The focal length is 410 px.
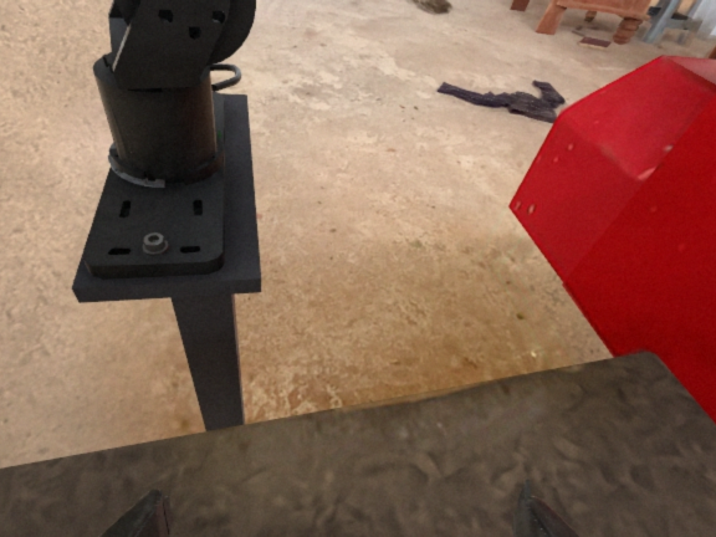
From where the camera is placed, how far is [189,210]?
0.779 feet

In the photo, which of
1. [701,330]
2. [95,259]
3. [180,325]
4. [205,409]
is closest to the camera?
[95,259]

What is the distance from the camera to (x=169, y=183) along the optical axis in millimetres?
251

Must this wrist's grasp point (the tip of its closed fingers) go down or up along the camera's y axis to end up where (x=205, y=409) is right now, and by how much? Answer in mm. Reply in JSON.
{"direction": "down", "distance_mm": 123}

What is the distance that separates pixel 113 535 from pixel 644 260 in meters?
0.41

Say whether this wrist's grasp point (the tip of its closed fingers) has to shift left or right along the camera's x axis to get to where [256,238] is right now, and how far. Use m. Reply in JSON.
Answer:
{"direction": "left", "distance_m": 0.059}

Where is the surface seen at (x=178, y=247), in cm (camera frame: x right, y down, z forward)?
(-9.8, -1.1, 21.6)

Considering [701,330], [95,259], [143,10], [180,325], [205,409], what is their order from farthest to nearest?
[205,409] > [180,325] > [701,330] > [95,259] > [143,10]

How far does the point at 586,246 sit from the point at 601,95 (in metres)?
0.16

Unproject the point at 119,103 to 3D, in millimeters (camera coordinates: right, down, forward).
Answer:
(-129, -89, 214)

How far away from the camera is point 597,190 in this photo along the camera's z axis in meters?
0.41

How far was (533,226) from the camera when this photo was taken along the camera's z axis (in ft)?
1.63

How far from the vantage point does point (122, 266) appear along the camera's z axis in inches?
7.99

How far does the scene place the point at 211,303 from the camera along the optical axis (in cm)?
36.2

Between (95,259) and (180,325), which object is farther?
(180,325)

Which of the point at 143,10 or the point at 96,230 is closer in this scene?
the point at 143,10

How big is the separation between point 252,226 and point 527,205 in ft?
1.22

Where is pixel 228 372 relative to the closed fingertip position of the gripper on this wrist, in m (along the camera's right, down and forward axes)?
(-0.144, 0.062, 0.361)

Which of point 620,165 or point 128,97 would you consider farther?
point 620,165

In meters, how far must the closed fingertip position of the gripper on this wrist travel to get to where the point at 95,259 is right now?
0.18

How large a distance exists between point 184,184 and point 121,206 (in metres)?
0.04

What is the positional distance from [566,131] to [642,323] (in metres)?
0.21

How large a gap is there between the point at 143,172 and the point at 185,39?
0.09 metres

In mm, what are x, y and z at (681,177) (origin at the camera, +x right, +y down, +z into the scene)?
(247, -70, 331)

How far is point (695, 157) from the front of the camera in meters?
0.32

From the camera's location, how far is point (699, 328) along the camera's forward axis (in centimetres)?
32.4

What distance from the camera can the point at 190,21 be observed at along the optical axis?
7.35 inches
